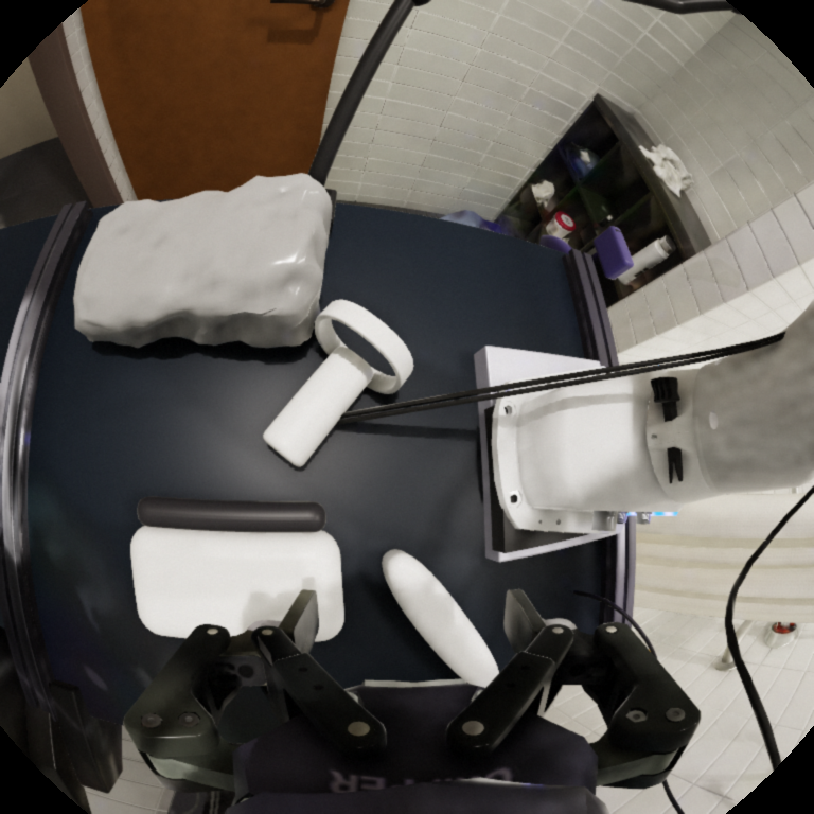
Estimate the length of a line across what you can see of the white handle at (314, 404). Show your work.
Physical size ~ 12.7 cm
Opposite edges: (276, 451), (383, 322)
Apparent size = sqrt((383 - 276)**2 + (451 - 322)**2) = 168 px
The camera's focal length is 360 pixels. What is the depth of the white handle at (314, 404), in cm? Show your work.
Depth = focal length * physical size / apparent size = 360 * 12.7 / 168 = 27.2 cm
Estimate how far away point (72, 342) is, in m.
0.245
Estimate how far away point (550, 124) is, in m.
0.993
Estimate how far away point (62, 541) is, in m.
0.206
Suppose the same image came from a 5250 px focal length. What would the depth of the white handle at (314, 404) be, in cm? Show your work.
Depth = focal length * physical size / apparent size = 5250 * 12.7 / 168 = 396.9 cm
